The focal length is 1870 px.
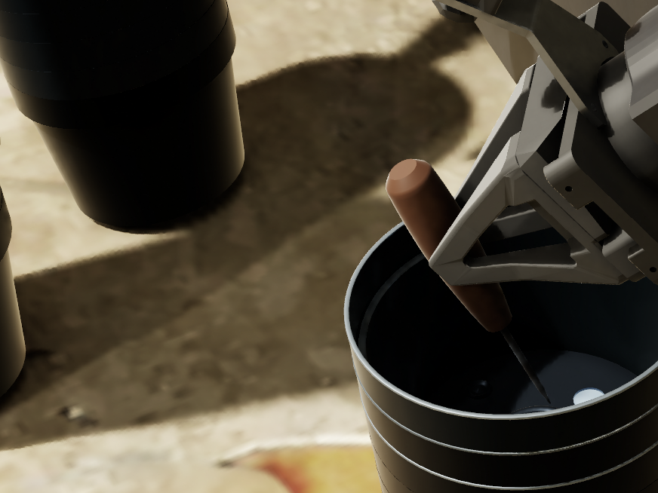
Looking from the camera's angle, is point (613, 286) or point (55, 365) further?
point (55, 365)

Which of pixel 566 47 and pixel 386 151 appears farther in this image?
pixel 386 151

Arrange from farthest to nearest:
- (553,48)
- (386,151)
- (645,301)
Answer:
(386,151)
(645,301)
(553,48)

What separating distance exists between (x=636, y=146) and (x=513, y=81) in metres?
0.586

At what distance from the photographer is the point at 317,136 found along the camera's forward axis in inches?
47.87

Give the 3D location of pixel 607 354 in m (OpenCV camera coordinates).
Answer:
(0.125, 0.048, 0.840)

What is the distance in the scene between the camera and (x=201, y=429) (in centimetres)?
101.0

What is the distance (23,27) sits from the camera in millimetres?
1056

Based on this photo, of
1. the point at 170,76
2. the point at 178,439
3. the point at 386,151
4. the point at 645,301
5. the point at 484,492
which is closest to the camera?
the point at 484,492

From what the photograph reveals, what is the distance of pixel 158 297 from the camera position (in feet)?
3.618

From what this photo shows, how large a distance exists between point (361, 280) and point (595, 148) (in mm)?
160

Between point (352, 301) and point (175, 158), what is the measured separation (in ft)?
1.190

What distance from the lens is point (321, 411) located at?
1.012 metres

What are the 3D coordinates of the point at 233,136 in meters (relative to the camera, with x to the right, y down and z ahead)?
(-0.059, -0.068, 1.152)

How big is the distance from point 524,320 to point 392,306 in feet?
0.239

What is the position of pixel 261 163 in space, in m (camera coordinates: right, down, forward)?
(-0.043, -0.053, 1.199)

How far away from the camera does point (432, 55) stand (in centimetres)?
127.8

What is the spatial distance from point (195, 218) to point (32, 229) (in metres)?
0.104

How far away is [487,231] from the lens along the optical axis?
2.455 feet

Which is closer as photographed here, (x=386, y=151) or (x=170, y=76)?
(x=170, y=76)

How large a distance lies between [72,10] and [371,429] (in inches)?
14.73

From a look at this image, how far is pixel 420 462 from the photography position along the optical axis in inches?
29.24

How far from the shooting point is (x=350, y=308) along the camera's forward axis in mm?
773
